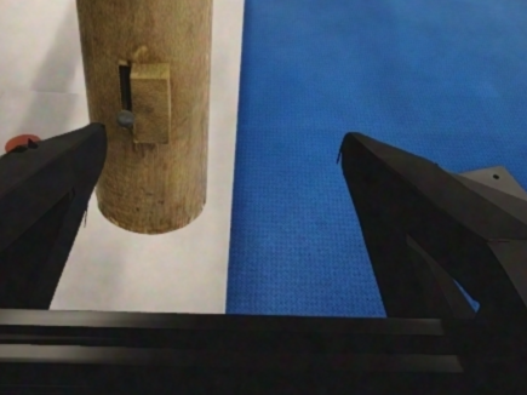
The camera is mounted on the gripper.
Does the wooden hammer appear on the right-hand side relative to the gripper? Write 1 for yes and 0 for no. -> 0
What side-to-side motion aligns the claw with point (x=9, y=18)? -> 17.1 cm left
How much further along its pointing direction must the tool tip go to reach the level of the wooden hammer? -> 2.2 cm
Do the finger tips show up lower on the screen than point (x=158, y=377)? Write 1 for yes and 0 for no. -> 0
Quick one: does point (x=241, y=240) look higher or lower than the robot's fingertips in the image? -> lower
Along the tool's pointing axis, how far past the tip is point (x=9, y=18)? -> 28.2 cm
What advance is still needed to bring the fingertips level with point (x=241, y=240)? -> 8.4 cm
